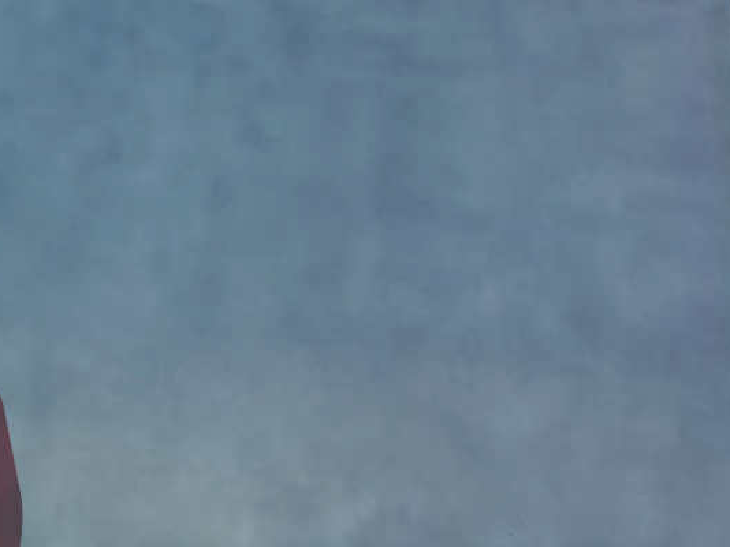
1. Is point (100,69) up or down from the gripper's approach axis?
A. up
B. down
B
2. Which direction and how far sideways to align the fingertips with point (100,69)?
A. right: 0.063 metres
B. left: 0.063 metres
B
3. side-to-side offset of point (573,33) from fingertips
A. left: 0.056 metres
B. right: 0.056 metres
B
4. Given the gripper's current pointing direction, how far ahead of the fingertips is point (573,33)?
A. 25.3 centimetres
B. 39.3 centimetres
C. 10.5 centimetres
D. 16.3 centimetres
D
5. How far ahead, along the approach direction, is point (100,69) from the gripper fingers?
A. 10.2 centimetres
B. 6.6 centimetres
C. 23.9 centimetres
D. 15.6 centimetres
D
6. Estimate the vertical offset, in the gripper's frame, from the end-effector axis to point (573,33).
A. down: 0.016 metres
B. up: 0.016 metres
A
